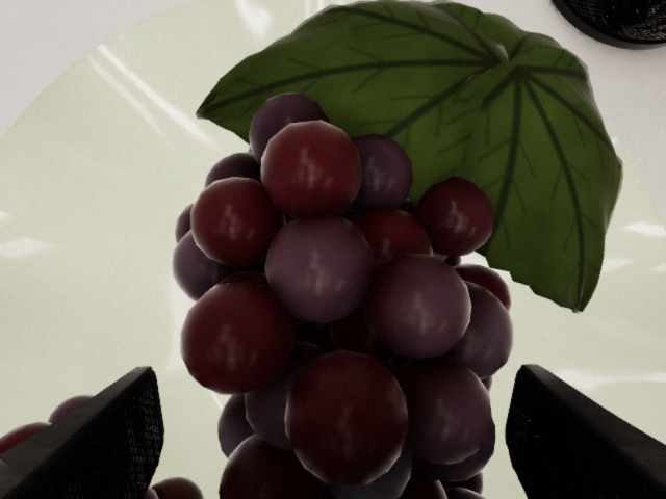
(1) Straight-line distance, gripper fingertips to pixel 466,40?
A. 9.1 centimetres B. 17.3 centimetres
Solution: A
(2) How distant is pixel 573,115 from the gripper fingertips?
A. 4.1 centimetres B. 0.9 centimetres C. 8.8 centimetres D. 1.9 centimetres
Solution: C
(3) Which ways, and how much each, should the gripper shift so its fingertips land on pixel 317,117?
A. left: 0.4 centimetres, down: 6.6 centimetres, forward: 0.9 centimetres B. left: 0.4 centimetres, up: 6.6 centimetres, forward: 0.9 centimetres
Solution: B
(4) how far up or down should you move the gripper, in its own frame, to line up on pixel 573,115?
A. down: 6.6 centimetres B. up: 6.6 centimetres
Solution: B
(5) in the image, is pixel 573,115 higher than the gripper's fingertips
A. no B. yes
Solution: B
